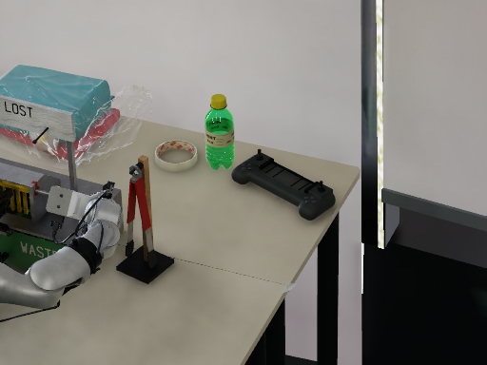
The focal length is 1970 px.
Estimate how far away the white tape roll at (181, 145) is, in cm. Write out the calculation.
Real size ≈ 8.4 cm
Opposite edges: (155, 155), (196, 155)
Size in the image = 196 - 155 = 41 px
Depth = focal length · real size / size in the image = 1970 · 8.4 / 41 = 403.6 cm
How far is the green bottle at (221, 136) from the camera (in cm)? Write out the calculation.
Real size ≈ 6.0 cm
Opposite edges: (204, 136), (234, 136)
Size in the image = 234 - 204 = 30 px
Depth = focal length · real size / size in the image = 1970 · 6.0 / 30 = 394.0 cm
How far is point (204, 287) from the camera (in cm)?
365.1
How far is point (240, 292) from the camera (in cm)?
363.7
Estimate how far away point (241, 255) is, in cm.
372.7
